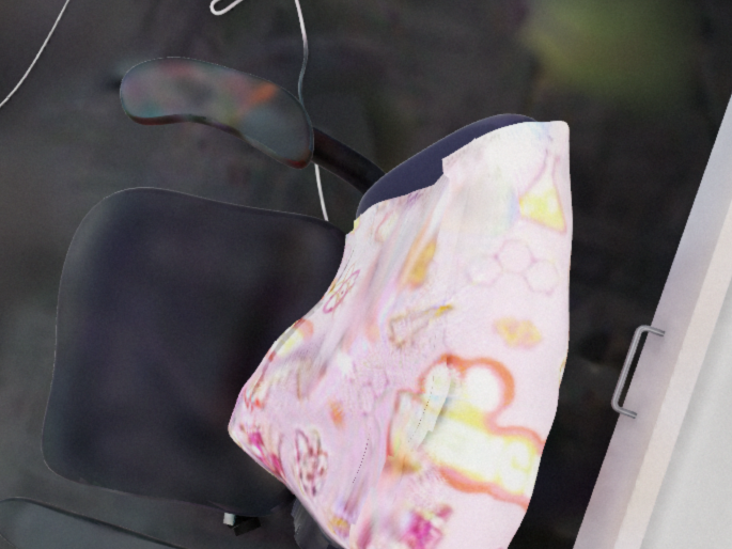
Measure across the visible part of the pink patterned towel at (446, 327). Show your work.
Real span: about 40.5 cm
Opposite edges: (337, 542), (553, 121)
Span in the image = sqrt((553 - 337)^2 + (542 - 121)^2) = 473 px
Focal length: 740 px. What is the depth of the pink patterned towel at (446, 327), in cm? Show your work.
Distance from the camera = focal length * real span / span in the image = 740 * 40.5 / 473 = 63.4 cm
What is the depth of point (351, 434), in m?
0.727
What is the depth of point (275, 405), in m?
0.881
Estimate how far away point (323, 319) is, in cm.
85.5
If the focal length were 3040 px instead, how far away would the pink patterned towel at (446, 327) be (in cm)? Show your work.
Distance from the camera = focal length * real span / span in the image = 3040 * 40.5 / 473 = 260.3 cm
